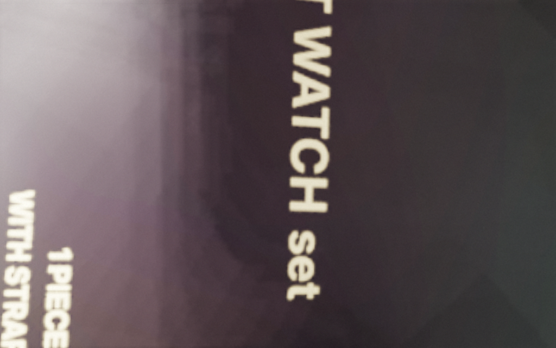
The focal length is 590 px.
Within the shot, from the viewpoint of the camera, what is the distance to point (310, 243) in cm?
9.4

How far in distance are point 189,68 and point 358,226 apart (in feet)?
0.12

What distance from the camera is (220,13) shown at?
0.304 ft

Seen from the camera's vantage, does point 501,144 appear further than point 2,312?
Yes

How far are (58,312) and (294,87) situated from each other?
0.159ft

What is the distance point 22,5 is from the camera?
0.280 ft

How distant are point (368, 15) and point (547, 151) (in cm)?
4.0

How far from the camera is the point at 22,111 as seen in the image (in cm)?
8.5

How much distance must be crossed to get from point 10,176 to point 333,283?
0.166 ft

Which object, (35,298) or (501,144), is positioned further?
(501,144)

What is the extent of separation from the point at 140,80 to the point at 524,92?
0.218ft

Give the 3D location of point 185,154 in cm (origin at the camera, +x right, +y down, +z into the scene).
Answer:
(-1.4, -0.3, 9.0)

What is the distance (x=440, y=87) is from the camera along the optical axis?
10.1cm

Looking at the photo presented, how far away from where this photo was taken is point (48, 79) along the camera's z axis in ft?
0.28

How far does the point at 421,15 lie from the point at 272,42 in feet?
0.09

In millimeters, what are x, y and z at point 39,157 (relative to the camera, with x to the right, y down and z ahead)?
(-34, -2, 85)

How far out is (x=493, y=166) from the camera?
0.10 meters

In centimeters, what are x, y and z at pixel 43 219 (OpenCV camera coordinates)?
(-3.3, 0.7, 8.4)

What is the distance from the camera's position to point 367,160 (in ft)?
0.32

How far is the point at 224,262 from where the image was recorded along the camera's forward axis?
0.297 feet
